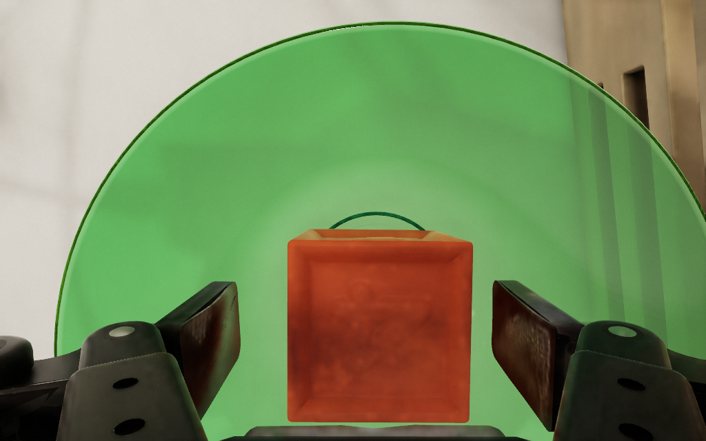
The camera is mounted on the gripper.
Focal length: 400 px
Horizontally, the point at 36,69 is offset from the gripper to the left.
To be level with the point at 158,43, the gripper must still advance 2.2 inches.
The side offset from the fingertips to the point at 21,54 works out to 5.5 inches left.
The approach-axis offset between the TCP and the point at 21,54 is 2.2 inches.
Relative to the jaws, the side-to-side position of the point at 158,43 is 3.3 inches left.
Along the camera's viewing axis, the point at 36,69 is 6.6 inches out.
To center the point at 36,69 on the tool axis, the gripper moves 5.3 inches left and 3.3 inches up.
